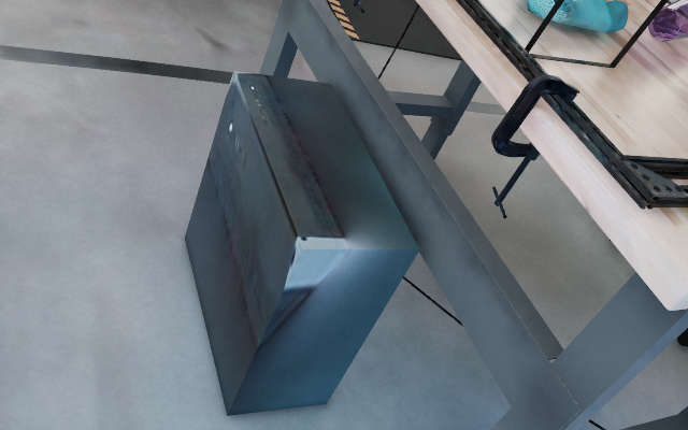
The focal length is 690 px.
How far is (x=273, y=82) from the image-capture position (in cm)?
136.7

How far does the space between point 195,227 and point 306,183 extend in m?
0.481

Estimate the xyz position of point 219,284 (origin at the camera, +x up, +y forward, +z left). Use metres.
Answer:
(-0.140, 1.388, 0.250)

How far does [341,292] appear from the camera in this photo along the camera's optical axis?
1.159 m

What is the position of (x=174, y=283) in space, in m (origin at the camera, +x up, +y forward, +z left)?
(-0.151, 1.523, 0.374)

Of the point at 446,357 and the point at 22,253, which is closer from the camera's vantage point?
the point at 22,253

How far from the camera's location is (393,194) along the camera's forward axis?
1276 mm

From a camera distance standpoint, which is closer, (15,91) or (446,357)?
(446,357)

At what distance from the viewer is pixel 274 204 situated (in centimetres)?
114.3

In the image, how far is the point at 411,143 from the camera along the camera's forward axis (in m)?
1.254

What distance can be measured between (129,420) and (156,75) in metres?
1.159

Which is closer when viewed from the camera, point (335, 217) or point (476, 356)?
point (335, 217)

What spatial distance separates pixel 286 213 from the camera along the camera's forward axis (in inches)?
43.27

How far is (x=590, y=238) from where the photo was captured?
228.9 centimetres

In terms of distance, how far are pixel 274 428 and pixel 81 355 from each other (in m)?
0.397

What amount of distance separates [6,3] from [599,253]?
200.2 centimetres

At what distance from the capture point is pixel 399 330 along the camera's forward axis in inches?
65.46

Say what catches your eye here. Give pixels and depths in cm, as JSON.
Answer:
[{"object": "computer", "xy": [300, 304], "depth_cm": 114.5}]
